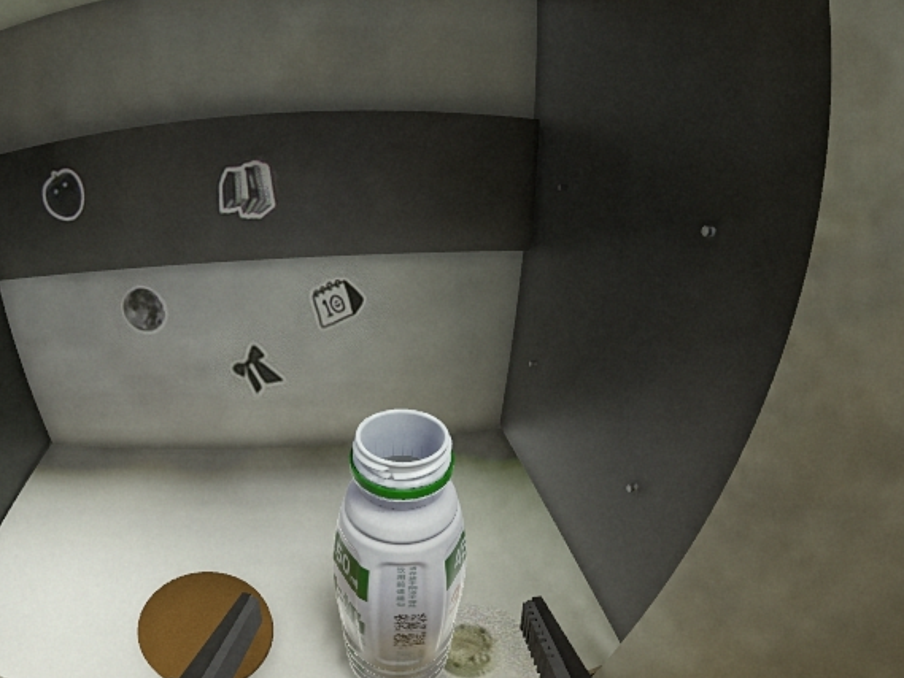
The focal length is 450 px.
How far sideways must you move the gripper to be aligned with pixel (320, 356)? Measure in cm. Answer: left: 7.1 cm
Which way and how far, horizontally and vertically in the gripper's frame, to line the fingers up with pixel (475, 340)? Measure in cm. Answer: right: 7.1 cm, then up: 9.2 cm
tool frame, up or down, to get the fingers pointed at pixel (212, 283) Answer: up
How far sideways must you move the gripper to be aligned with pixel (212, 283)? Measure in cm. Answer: left: 15.5 cm
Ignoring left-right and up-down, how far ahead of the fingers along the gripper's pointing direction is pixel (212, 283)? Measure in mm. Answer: 213 mm
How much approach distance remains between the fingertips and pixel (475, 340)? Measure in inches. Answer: 11.1 in
